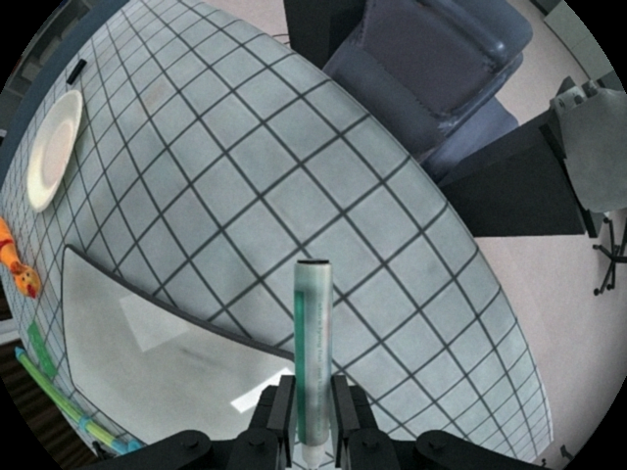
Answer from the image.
Which one is more distant from the lens: the marker at [311, 433] or the white plate at [61, 159]?

the white plate

Which one is more distant from the lens: the spot at pixel [214, 235] or the spot at pixel [436, 88]?

the spot at pixel [436, 88]

How far from the camera would you say the spot at pixel [363, 206] is? (in millimeters)

approximately 165 mm

Along the viewing direction, how far away is the spot at pixel [192, 322]? (in millimeters)

approximately 158 mm

